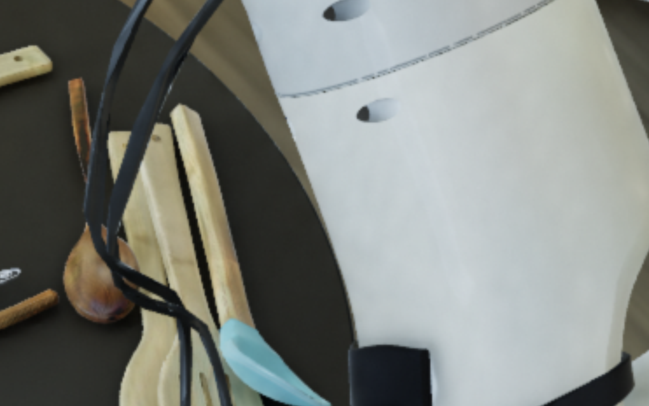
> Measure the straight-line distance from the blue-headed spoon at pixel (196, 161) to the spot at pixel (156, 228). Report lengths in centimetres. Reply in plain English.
distance from the blue-headed spoon at pixel (196, 161) to the spot at pixel (156, 228) is roughly 6 centimeters
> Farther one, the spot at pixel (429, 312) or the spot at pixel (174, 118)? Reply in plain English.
Given the spot at pixel (429, 312) and the spot at pixel (174, 118), the farther one from the lens is the spot at pixel (174, 118).
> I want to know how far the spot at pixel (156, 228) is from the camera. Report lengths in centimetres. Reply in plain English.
Along the camera's viewing axis, the spot at pixel (156, 228) is 165 centimeters out.
